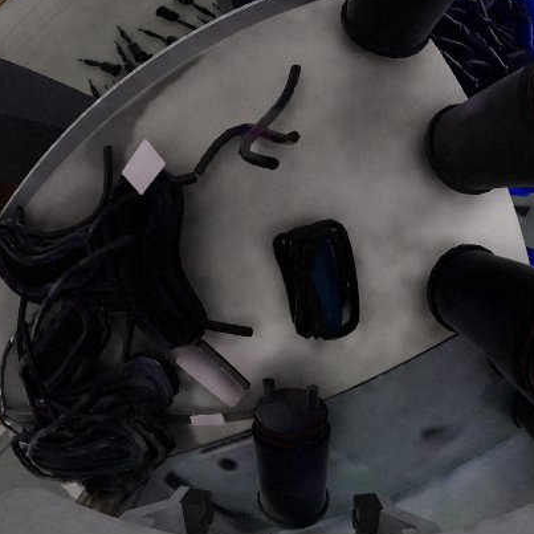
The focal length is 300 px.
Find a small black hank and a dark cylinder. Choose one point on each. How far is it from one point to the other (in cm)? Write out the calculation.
Small black hank: at (297, 251), depth: about 11.8 cm
Dark cylinder: at (286, 451), depth: about 12.6 cm
Offset across the image: about 8.9 cm
Depth offset = 12.6 - 11.8 = 0.8 cm
Straight-line distance = sqrt(offset across the image^2 + depth offset^2) = sqrt(8.9^2 + 0.8^2) = 8.9 cm
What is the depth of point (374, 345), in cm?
15.3
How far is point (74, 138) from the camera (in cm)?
11.5
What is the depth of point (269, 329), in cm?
15.1
